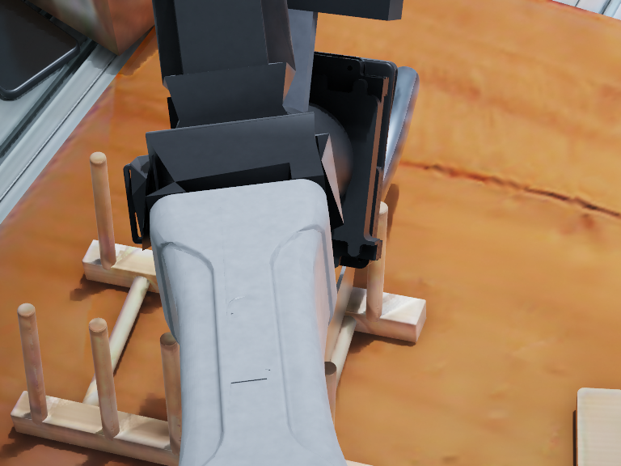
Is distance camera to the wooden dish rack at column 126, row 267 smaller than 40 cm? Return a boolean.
False
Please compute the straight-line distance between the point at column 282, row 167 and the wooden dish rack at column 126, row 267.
~42.7 cm
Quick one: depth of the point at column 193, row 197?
~64.3 cm
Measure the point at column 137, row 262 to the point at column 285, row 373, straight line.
~52.2 cm
